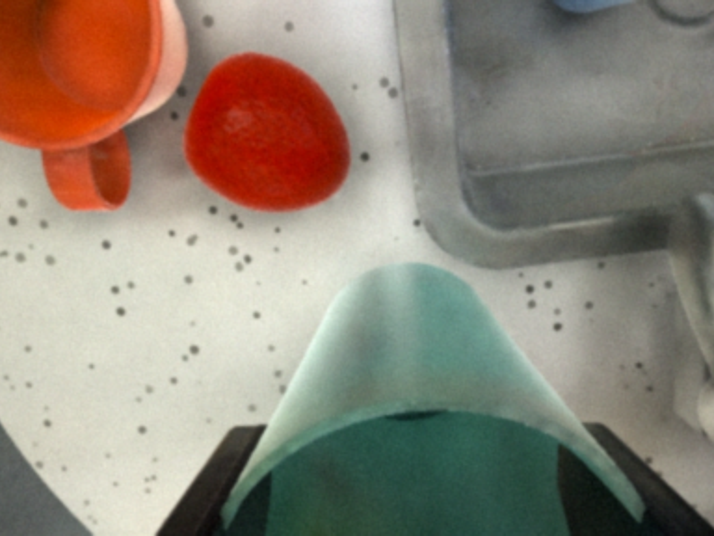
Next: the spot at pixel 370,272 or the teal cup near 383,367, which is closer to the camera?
the teal cup near 383,367

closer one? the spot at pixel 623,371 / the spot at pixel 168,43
the spot at pixel 168,43

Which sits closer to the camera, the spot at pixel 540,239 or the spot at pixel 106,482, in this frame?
the spot at pixel 540,239

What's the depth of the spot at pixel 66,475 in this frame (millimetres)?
208 millimeters

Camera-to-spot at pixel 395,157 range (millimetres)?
173 millimeters

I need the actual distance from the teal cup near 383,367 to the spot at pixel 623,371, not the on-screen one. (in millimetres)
161 millimeters

